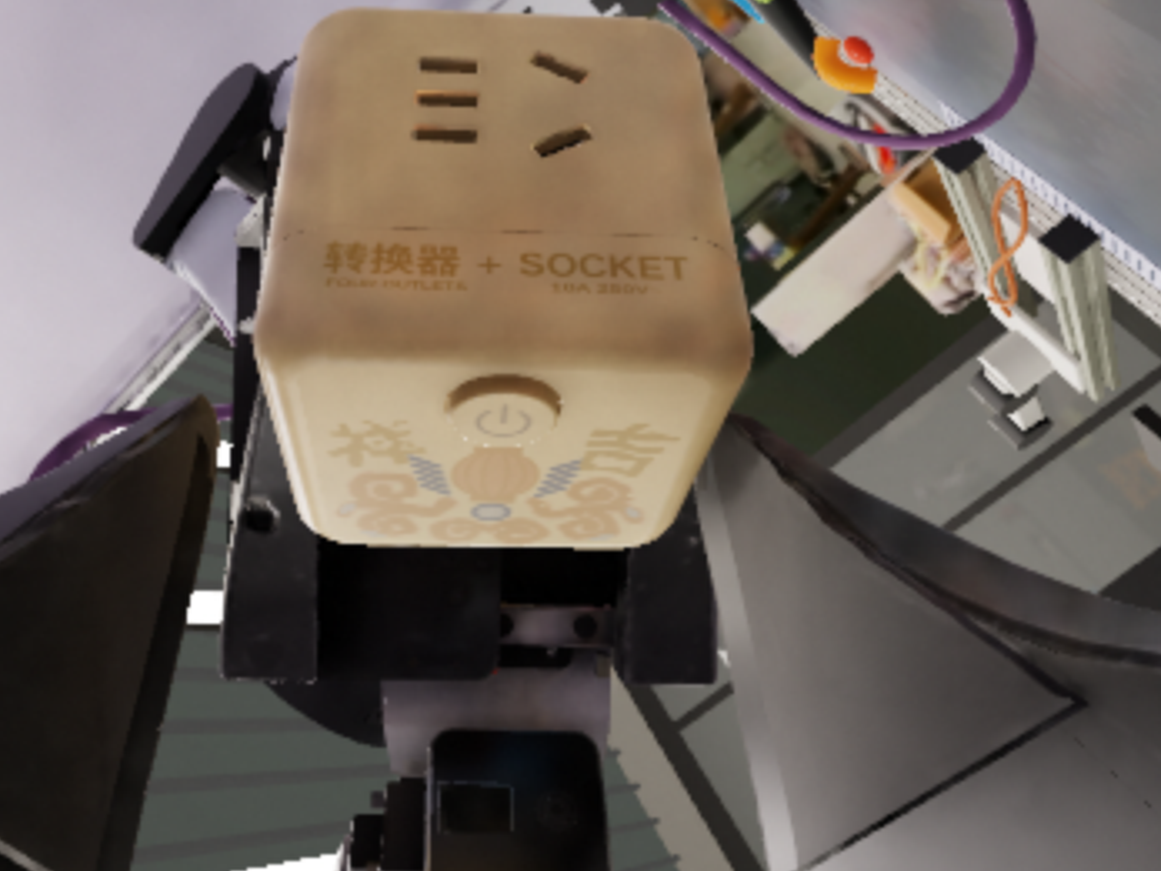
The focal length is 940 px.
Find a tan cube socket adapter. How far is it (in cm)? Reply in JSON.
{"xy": [508, 221], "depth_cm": 10.7}
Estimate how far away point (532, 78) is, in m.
0.121
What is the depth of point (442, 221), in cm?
10.7
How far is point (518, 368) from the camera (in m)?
0.103
